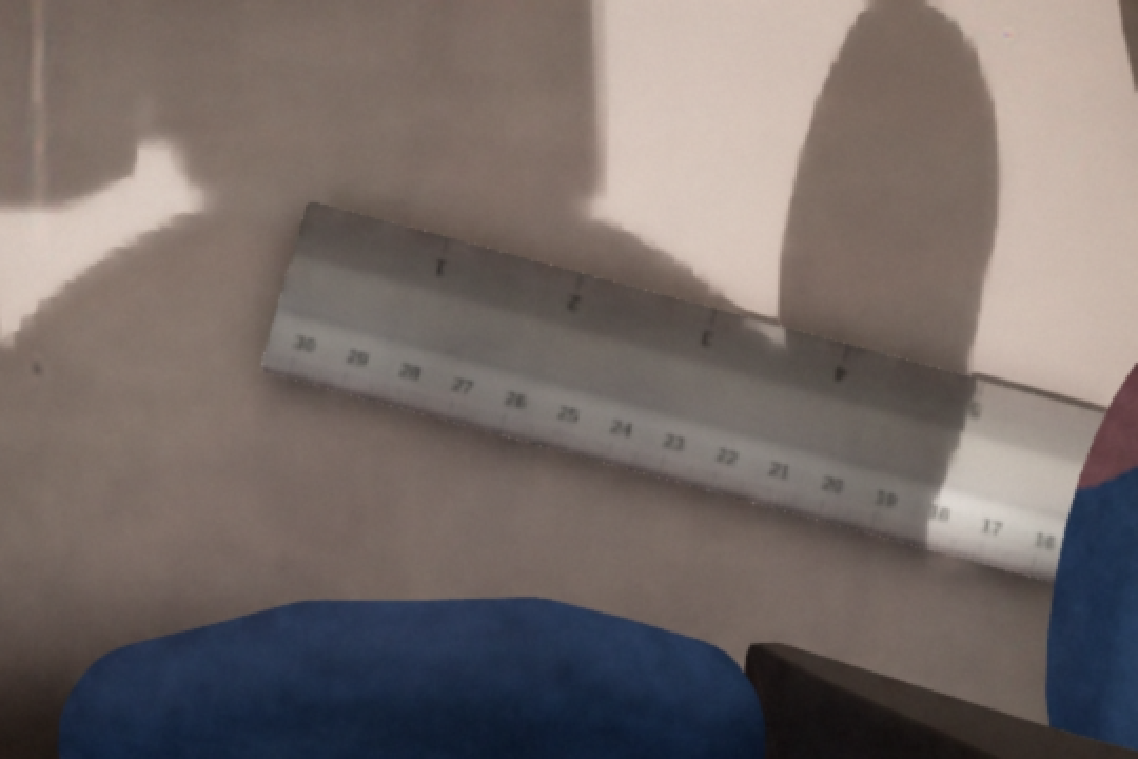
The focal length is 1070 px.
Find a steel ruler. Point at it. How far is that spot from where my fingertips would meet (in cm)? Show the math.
Where the fingertips would meet: at (326, 719), depth ~ 8.5 cm
Steel ruler: at (496, 346), depth ~ 19.7 cm
Forward = object depth - fingertip depth = 19.7 - 8.5 = 11.2 cm
Right of the fingertips ~ 1.7 cm
Down from the fingertips ~ -3.3 cm
Distance = sqrt(forward**2 + right**2 + down**2) = sqrt(11.2**2 + 1.7**2 + (-3.3)**2) = 11.8 cm
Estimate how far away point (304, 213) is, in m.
0.20
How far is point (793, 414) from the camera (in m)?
0.20
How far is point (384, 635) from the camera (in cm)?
6.3
